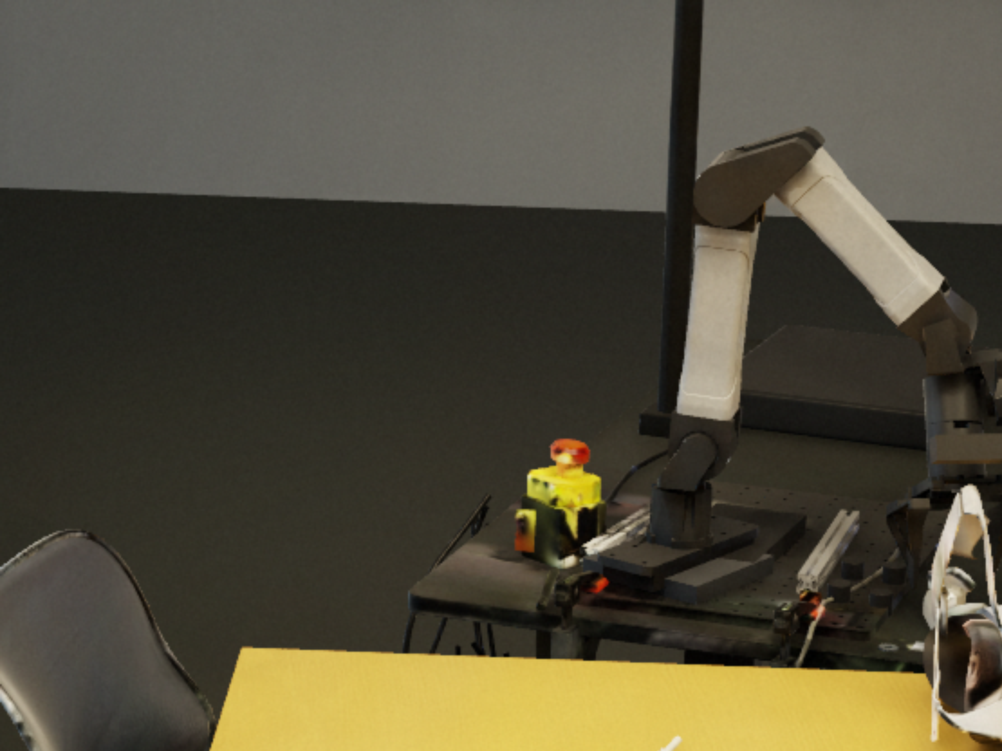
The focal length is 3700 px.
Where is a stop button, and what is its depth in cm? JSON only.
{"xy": [573, 504], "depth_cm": 380.7}
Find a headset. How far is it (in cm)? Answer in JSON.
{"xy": [972, 665], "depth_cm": 331.9}
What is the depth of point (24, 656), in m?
3.106
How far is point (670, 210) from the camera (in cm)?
426.2
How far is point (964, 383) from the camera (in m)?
3.646
